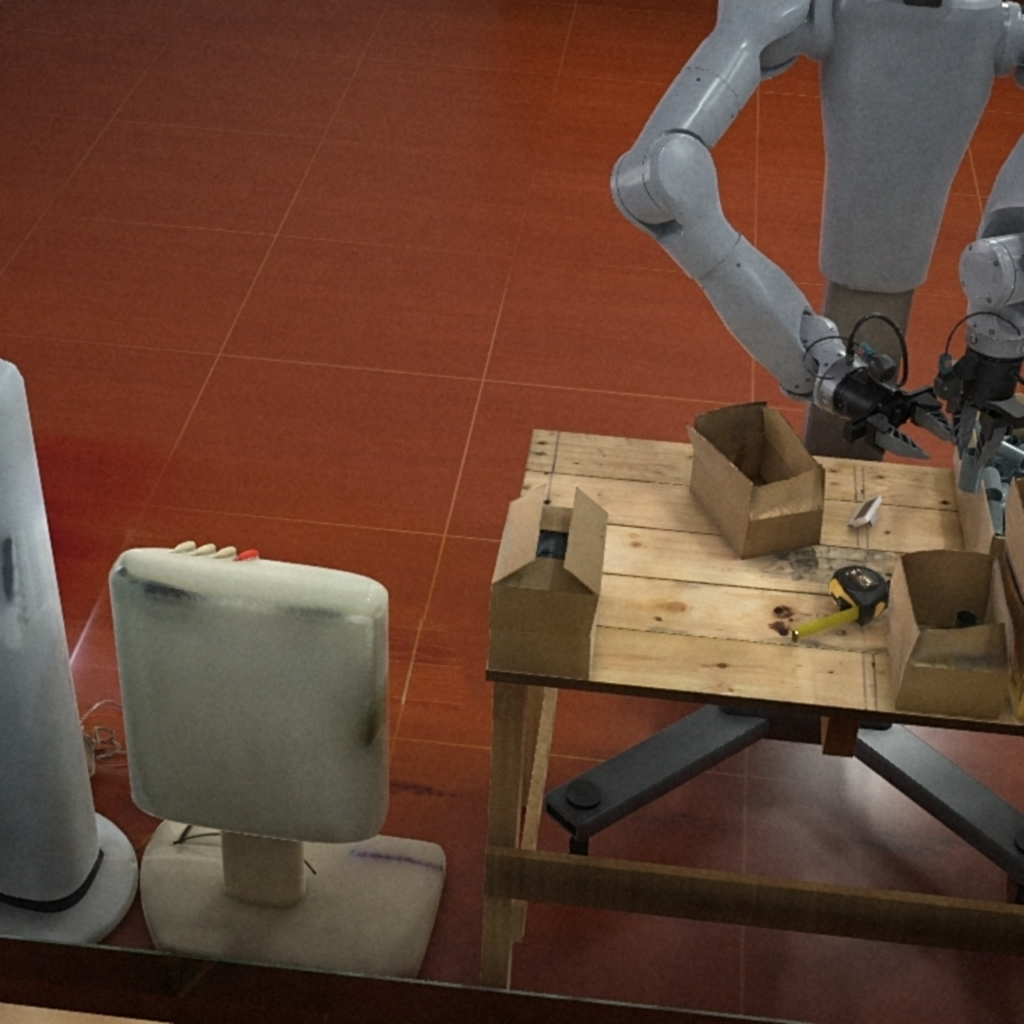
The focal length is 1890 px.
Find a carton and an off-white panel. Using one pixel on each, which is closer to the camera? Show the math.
Carton: pixel (539, 660), depth: about 226.3 cm
Off-white panel: pixel (234, 759), depth: about 256.1 cm
Comparison: 226.3 < 256.1
Closer: carton
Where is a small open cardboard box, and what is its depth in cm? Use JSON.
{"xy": [747, 456], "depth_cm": 261.9}
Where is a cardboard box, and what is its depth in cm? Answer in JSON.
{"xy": [947, 672], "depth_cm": 221.0}
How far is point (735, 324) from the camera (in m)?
2.43
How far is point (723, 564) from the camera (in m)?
2.48
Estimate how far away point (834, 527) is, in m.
2.56
